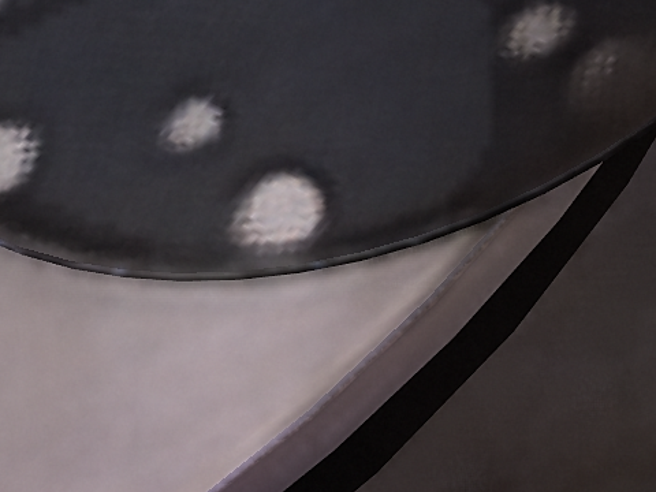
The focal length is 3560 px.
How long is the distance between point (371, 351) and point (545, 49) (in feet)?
0.184

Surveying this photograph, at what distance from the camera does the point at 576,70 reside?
539 millimetres

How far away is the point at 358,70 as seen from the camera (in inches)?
21.82

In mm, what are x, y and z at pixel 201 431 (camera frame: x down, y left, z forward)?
(27, 19, 527)

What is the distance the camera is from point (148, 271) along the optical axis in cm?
54.5

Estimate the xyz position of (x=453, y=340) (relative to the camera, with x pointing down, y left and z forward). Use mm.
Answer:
(15, -19, 553)

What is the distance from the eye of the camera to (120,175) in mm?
559

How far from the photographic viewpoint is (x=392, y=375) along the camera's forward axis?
20.85 inches

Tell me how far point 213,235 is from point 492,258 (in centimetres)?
4.4

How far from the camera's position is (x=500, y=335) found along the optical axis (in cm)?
56.0

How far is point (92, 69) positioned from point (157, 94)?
0.047 ft

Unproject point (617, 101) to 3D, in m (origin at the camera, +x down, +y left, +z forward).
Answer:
(-0.022, -0.043, 0.533)

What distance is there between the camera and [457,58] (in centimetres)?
54.9

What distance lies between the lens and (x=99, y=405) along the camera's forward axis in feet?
1.762

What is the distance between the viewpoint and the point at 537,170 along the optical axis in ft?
1.741
